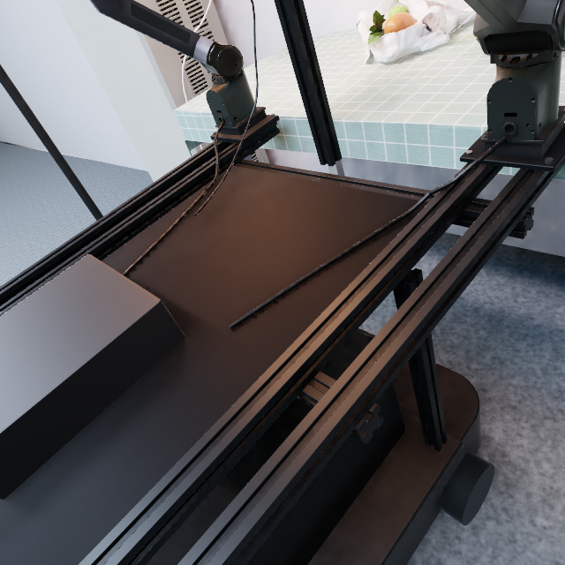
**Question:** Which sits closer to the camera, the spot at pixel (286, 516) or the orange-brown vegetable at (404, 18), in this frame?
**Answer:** spot at pixel (286, 516)

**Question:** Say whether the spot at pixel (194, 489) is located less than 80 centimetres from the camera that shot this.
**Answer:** Yep.

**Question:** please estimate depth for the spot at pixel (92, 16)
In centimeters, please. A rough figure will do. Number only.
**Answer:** 163

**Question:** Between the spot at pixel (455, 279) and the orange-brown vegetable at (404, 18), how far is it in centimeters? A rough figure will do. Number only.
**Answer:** 81

